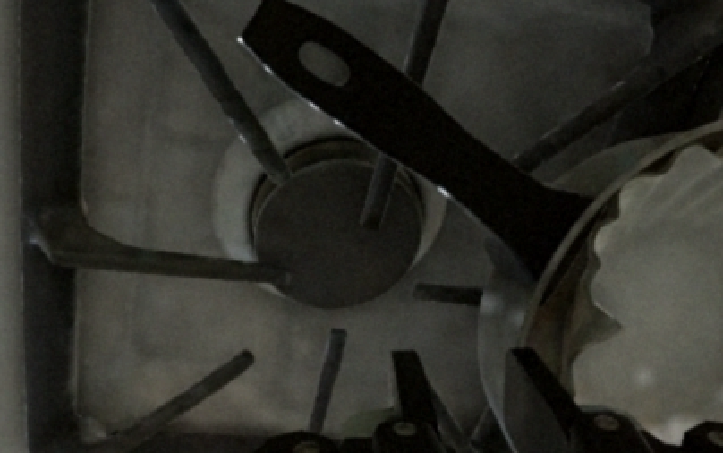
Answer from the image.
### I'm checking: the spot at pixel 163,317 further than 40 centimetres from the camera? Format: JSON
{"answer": false}

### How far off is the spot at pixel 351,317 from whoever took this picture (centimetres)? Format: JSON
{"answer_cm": 32.6}

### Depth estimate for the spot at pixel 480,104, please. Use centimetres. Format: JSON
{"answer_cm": 28.1}

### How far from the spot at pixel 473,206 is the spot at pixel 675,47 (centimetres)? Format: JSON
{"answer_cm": 9.4}

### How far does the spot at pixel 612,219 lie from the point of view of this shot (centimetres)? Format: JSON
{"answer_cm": 20.4}

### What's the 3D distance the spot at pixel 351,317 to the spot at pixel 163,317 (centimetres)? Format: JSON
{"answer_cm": 8.9}

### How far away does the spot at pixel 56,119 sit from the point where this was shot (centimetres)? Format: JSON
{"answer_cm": 21.5}

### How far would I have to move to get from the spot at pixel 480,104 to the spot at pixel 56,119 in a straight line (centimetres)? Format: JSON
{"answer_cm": 16.3}

